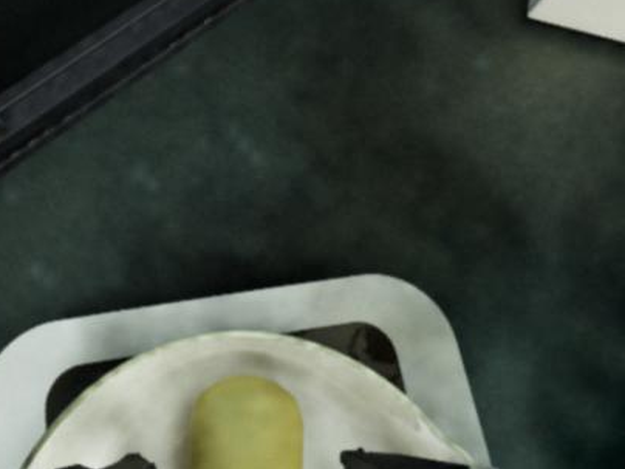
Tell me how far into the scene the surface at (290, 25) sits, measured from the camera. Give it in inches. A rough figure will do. About 8 inches.
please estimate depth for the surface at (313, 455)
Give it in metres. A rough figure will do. I'd estimate 0.13 metres.
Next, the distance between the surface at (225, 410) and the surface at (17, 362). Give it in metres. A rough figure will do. Approximately 0.07 metres.
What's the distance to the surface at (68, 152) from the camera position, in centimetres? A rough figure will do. I'd estimate 17 centimetres.
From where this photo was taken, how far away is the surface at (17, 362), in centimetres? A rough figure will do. Its depth is about 12 centimetres.
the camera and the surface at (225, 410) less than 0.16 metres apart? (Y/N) Y
